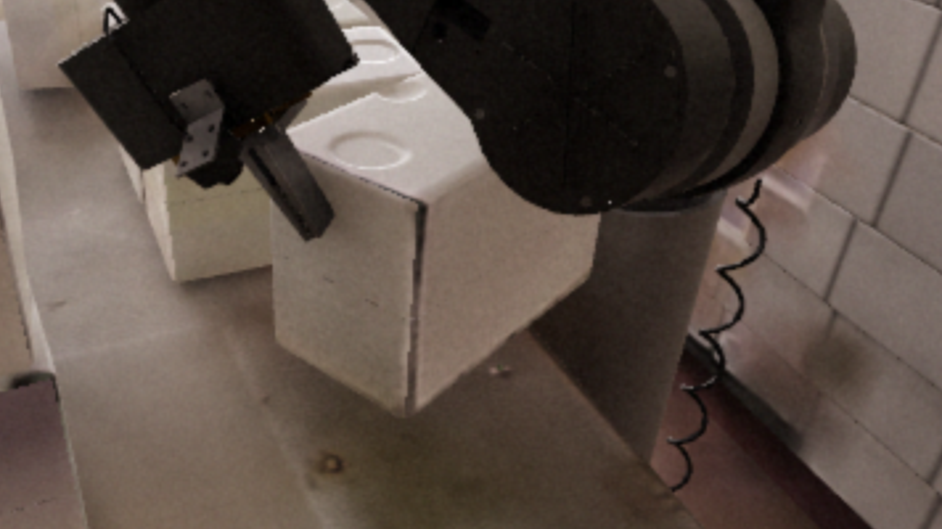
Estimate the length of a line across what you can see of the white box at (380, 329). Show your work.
Physical size: about 19.2 cm
Endpoints: (278, 342), (549, 308)
Size in pixels = sqrt((549 - 278)^2 + (342 - 308)^2) = 273 px
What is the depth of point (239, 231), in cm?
75.9
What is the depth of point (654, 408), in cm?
94.0
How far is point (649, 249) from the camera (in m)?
0.811
